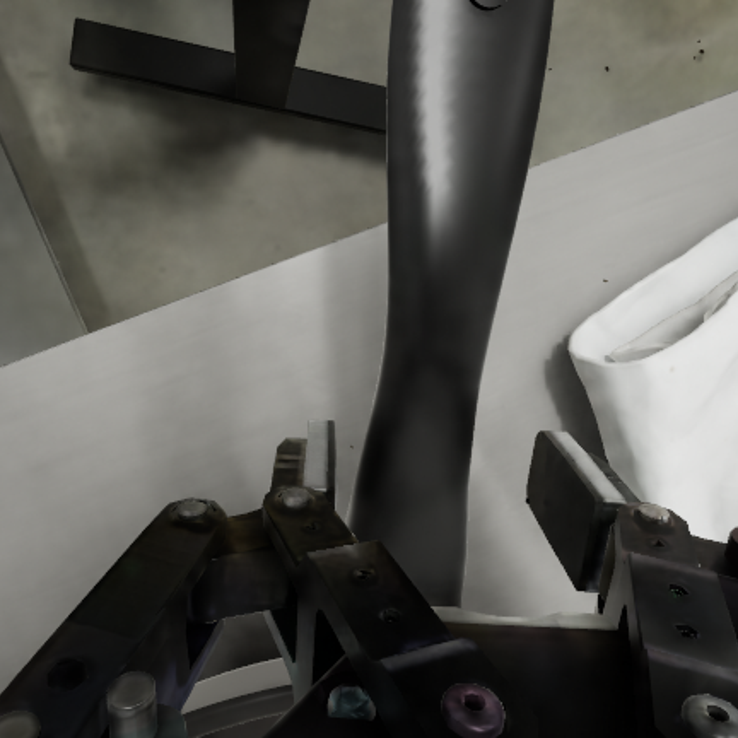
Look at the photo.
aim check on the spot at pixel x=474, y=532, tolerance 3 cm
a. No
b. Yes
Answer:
a.
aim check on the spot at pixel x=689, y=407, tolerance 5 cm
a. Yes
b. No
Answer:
b.
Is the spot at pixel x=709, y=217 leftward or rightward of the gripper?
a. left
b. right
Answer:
b.
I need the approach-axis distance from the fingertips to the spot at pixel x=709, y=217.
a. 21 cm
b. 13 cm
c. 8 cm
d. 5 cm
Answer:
c.
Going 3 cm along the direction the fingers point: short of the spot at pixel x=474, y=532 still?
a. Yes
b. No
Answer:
a.
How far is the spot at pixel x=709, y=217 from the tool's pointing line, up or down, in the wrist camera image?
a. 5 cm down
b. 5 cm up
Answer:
b.
